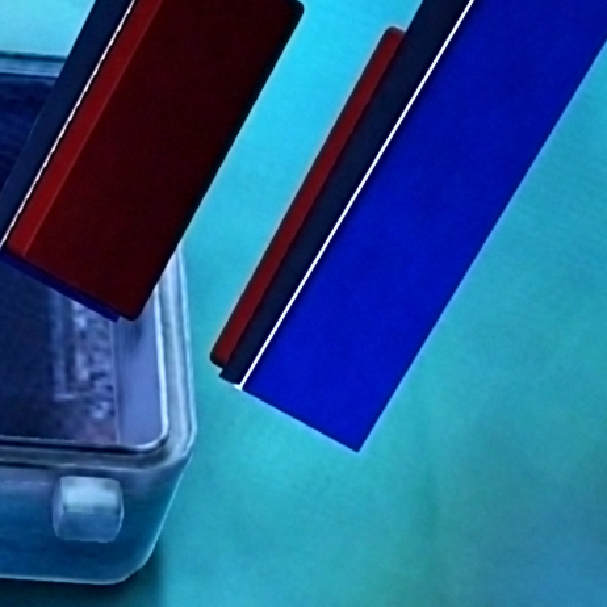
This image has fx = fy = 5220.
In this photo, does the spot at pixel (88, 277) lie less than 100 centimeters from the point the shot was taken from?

Yes.

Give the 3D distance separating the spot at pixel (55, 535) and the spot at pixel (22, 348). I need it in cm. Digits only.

5.2

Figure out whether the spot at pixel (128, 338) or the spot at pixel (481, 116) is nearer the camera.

spot at pixel (481, 116)

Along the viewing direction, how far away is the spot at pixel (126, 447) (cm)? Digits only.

82.7

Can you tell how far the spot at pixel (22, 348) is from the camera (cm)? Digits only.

87.9

